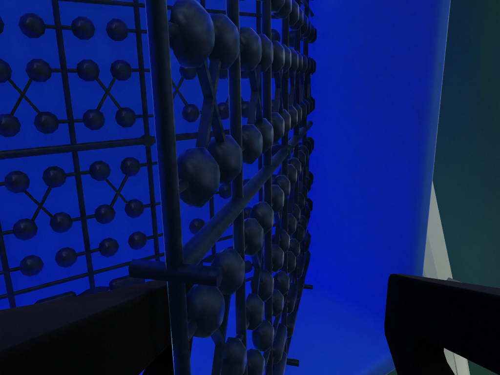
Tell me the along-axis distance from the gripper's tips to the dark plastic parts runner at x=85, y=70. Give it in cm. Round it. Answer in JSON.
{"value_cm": 9}
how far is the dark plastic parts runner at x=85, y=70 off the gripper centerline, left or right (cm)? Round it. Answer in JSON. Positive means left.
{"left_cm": 7}
